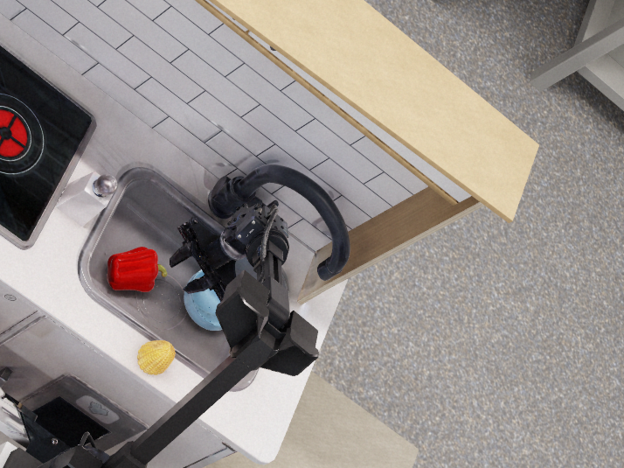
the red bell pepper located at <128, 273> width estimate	5 cm
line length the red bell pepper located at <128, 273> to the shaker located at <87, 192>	14 cm
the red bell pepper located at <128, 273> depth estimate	241 cm
